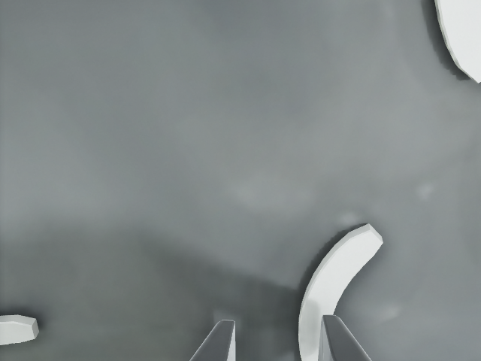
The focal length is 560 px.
The distance from the fingertips to the spot at (16, 232) is 5.7 centimetres.
The left/right gap between the gripper fingers and the spot at (470, 165) measures 3.3 centimetres right.
Relative to the end effector, the spot at (382, 335) falls on the right.
